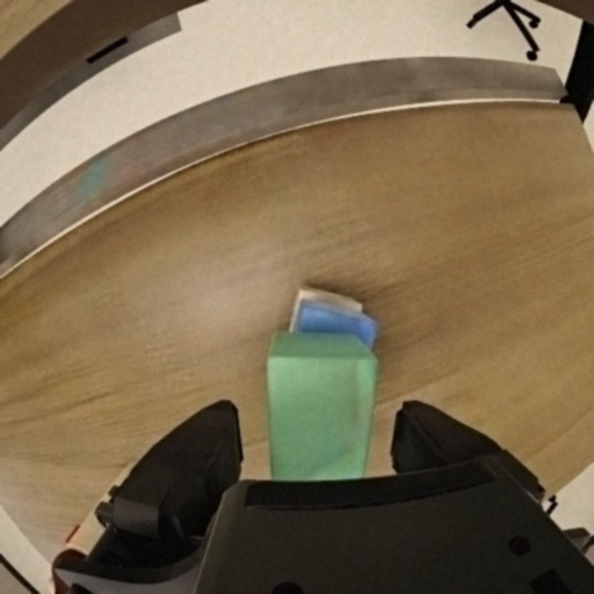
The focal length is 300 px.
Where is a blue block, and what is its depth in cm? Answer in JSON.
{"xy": [325, 316], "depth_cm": 10.3}
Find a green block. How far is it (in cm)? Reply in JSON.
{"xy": [318, 384], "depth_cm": 7.4}
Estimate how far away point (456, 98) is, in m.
0.162
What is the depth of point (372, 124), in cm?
15.0
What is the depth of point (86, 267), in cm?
15.6
